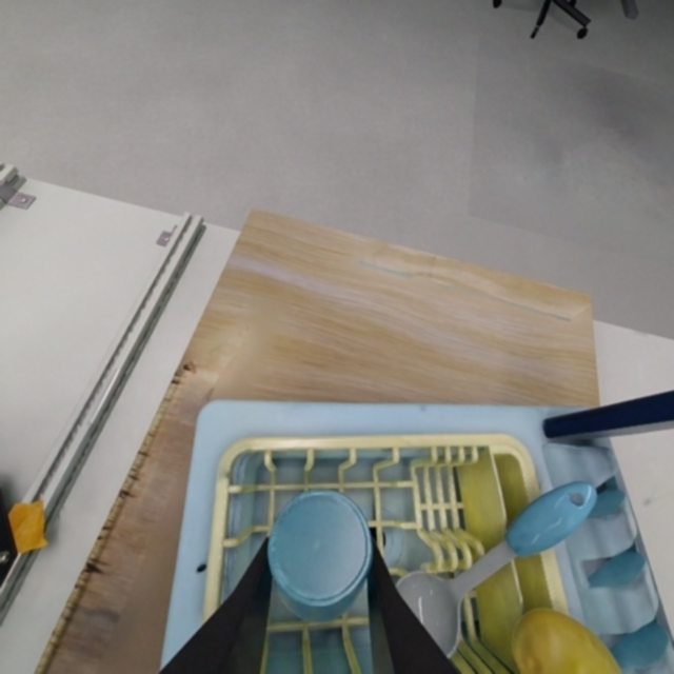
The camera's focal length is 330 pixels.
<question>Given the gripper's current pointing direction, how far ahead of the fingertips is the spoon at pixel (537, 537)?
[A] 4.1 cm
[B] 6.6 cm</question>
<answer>[A]</answer>
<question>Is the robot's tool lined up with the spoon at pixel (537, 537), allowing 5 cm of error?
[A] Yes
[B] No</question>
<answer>[B]</answer>
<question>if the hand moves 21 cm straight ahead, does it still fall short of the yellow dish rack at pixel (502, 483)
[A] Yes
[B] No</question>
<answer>[B]</answer>
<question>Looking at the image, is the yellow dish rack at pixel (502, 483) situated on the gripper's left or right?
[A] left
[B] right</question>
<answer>[B]</answer>
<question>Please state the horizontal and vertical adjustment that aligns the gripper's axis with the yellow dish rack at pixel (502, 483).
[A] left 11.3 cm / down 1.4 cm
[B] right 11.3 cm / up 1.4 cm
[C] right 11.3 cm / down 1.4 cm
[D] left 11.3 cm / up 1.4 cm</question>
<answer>[C]</answer>
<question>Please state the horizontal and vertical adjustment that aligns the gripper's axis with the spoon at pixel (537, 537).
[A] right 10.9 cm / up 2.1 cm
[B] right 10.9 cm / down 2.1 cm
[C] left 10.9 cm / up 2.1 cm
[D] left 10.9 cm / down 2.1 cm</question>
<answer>[B]</answer>
